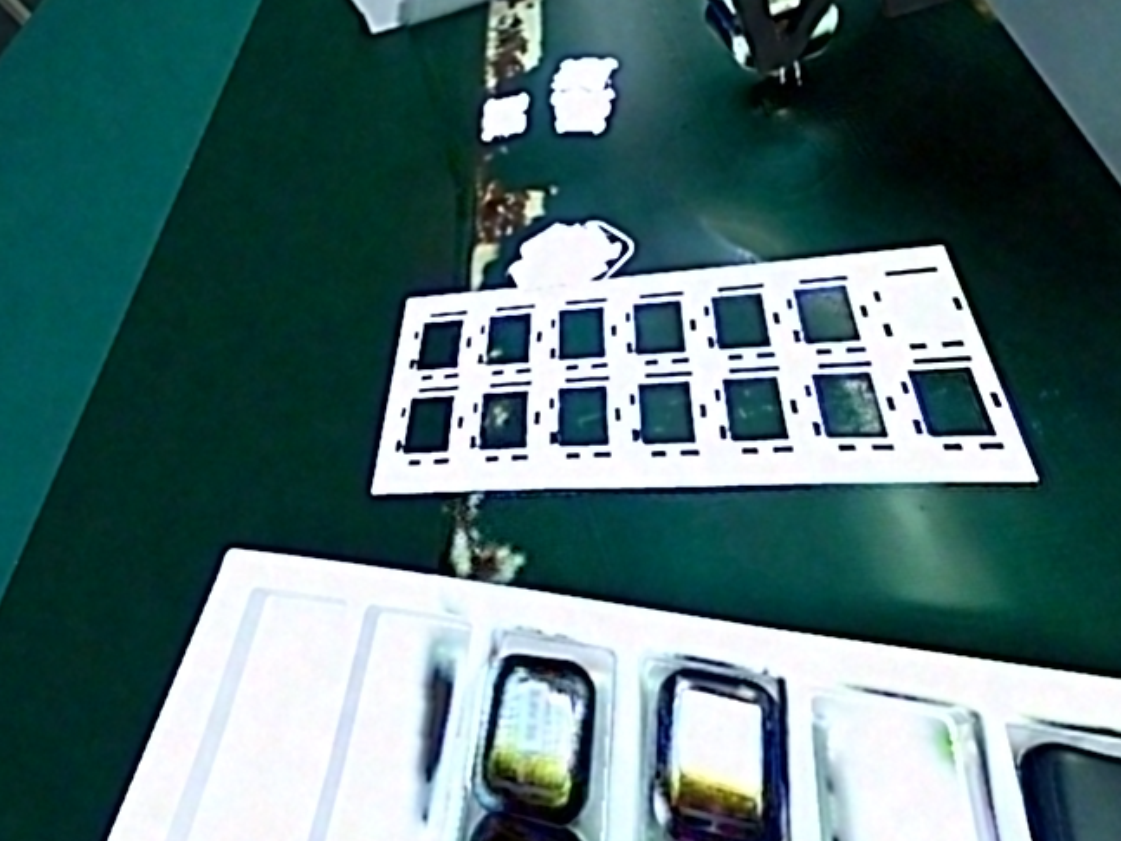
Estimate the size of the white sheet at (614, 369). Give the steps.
Physical size ≈ 28.1 cm
Edge pixels: (395, 374), (989, 363)
Apparent size = sqrt((989 - 395)^2 + (374 - 363)^2) = 594 px
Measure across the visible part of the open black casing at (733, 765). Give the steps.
Physical size ≈ 4.1 cm
Edge pixels: (655, 762), (784, 767)
Apparent size = sqrt((784 - 655)^2 + (767 - 762)^2) = 129 px
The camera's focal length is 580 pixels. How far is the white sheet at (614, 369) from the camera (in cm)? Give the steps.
Depth = focal length * physical size / apparent size = 580 * 28.1 / 594 = 27.4 cm
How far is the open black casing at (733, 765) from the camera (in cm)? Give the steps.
Depth = focal length * physical size / apparent size = 580 * 4.1 / 129 = 18.4 cm
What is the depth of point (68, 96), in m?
0.58
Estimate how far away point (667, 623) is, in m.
0.21
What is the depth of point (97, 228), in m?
0.46
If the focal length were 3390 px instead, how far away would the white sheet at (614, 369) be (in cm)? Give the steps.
Depth = focal length * physical size / apparent size = 3390 * 28.1 / 594 = 160.4 cm
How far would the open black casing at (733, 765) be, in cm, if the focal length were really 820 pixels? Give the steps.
Depth = focal length * physical size / apparent size = 820 * 4.1 / 129 = 26.1 cm
